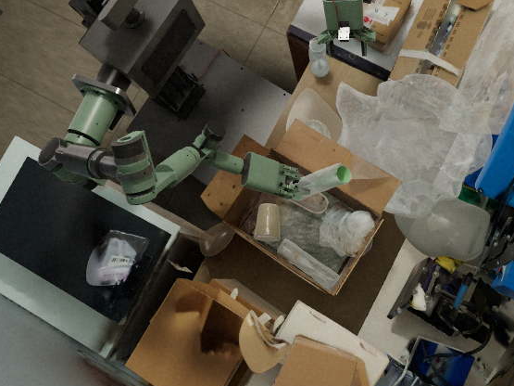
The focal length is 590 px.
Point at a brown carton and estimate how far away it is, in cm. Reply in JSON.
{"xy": [200, 369], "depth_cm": 152.6}
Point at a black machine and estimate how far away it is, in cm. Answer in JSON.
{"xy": [56, 218], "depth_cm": 195.0}
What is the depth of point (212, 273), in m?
2.012
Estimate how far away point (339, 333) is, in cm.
154.3
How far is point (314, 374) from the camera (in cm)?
140.8
